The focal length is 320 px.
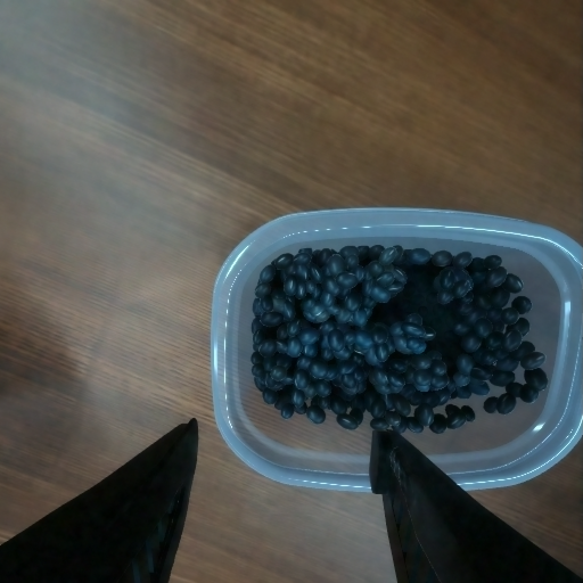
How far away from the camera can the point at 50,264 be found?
192 mm

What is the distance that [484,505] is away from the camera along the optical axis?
0.23 meters

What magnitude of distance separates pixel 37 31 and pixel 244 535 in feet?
1.10

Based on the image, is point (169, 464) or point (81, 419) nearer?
point (169, 464)

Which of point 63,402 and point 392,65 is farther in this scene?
point 63,402

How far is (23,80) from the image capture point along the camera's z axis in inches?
6.96

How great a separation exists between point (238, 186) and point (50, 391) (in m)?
0.18

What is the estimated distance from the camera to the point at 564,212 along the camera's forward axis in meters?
0.20

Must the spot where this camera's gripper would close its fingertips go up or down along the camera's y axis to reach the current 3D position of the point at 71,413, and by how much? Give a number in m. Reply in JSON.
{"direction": "down", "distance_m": 0.037}

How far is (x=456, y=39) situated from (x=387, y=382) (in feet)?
0.64

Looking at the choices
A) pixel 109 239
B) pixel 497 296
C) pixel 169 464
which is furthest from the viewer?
pixel 109 239

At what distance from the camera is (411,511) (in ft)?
0.20

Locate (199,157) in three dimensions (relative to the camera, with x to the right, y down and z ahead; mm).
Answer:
(-54, -78, 186)

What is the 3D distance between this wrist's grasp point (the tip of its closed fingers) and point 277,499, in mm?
166

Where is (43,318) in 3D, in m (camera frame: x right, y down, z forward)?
(-0.154, 0.017, 0.197)

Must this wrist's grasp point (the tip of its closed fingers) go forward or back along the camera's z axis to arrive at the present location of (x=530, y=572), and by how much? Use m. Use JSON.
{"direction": "back", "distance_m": 0.050}

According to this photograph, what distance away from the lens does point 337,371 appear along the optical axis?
6.37 inches

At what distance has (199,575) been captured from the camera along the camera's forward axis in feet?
0.75

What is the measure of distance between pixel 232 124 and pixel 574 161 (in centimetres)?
20.6

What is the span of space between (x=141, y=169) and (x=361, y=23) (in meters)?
0.15

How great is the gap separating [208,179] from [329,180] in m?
0.07

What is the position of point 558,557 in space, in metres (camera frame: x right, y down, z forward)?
(0.198, 0.197, 0.234)

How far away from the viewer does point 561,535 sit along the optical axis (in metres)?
0.23

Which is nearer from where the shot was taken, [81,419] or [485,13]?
[485,13]

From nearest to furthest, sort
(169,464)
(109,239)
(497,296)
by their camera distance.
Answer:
(169,464) → (497,296) → (109,239)

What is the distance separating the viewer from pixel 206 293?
19.8 cm

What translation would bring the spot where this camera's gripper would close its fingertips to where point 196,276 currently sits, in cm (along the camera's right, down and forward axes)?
(-5.7, -5.2, 10.6)
